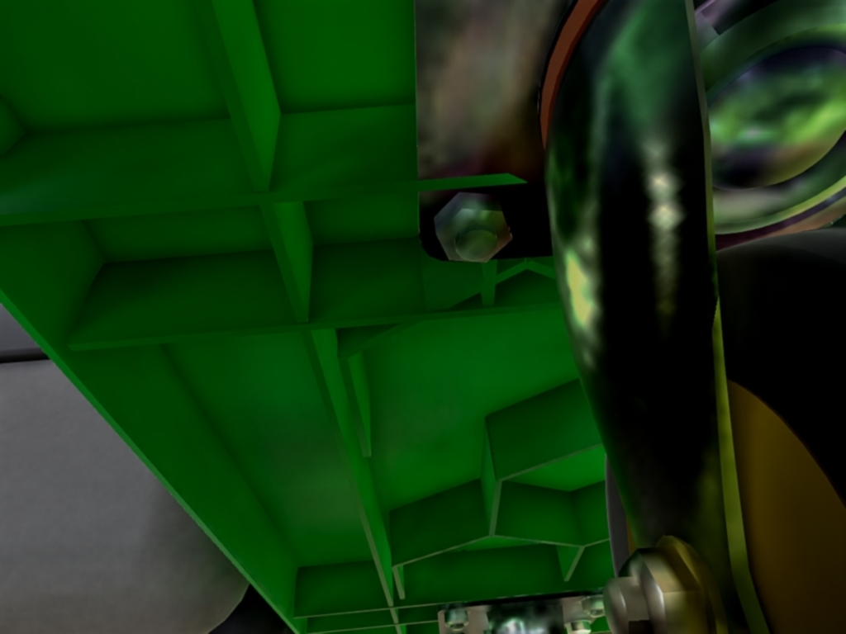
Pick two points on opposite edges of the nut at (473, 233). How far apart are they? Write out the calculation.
Physical size: about 1.4 cm
Edge pixels: (458, 192), (484, 261)
Size in pixels = sqrt((484 - 458)^2 + (261 - 192)^2) = 74 px
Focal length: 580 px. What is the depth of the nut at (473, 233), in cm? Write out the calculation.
Depth = focal length * physical size / size in pixels = 580 * 1.4 / 74 = 11.0 cm
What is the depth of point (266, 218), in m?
0.11
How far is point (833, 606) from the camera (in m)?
0.05
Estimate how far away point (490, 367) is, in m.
0.20
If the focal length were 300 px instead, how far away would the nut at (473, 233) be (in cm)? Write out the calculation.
Depth = focal length * physical size / size in pixels = 300 * 1.4 / 74 = 5.7 cm
